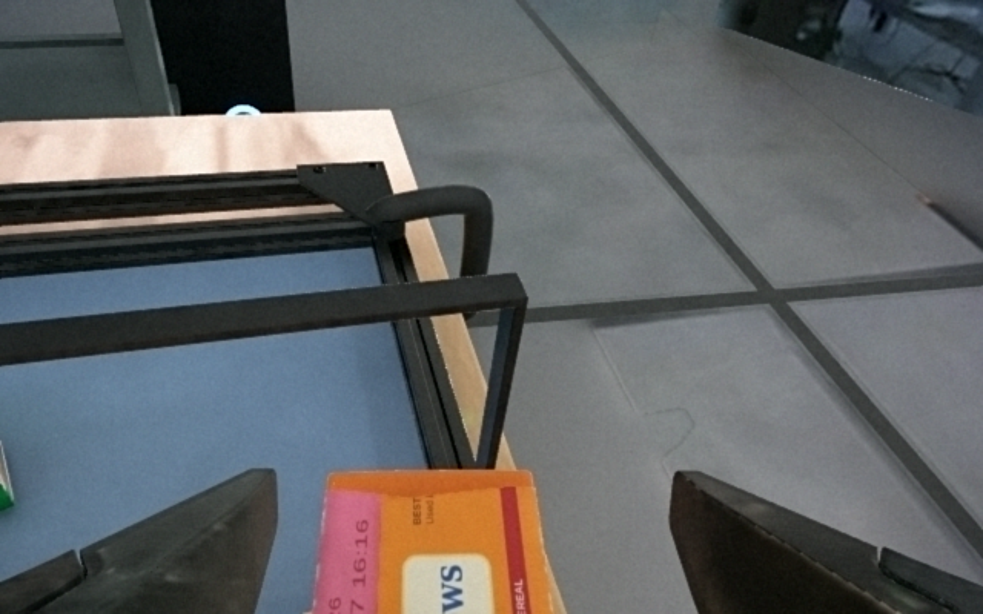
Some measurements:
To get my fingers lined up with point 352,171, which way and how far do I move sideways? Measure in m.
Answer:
left 0.070
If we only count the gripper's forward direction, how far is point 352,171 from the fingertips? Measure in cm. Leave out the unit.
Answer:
40.3
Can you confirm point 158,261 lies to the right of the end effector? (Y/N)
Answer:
N
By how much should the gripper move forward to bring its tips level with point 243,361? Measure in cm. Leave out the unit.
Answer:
26.8
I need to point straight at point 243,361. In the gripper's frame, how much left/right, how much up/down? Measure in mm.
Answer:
left 116, down 58
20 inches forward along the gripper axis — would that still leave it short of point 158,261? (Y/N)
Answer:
N
